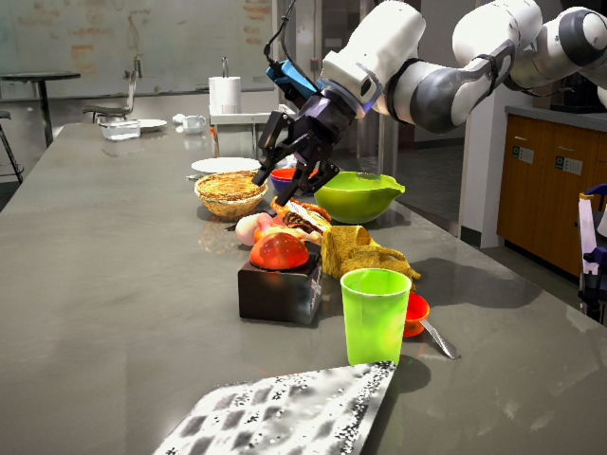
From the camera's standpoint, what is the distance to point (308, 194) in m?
1.581

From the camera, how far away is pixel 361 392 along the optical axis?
2.142ft

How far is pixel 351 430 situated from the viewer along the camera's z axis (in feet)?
1.936

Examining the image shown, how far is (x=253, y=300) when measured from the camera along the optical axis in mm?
874

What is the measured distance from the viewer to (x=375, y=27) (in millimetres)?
857

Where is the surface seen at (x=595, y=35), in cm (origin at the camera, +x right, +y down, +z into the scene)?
(51.6, -34.0, 104.9)

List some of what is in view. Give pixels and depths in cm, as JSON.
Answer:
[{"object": "box", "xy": [266, 286], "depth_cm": 86.3}, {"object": "small red cup", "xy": [418, 323], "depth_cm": 81.7}, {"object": "clear tub", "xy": [124, 131], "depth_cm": 248.0}, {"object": "green cup", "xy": [384, 291], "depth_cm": 77.7}, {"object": "wicker basket", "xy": [239, 188], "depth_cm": 153.2}]

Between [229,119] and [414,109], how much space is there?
3.532ft

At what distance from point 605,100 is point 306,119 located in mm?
873

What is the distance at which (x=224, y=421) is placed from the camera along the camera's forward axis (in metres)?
0.606

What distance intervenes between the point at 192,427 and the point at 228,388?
0.075 m

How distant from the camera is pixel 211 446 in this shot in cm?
56.8

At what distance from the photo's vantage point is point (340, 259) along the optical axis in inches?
38.33

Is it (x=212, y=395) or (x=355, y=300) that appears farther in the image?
(x=355, y=300)

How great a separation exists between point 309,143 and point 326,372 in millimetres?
336

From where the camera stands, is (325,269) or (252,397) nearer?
(252,397)

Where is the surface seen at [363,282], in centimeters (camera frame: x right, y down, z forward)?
(7.9, 7.3, 77.7)

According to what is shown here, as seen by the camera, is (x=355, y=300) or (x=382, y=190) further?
(x=382, y=190)
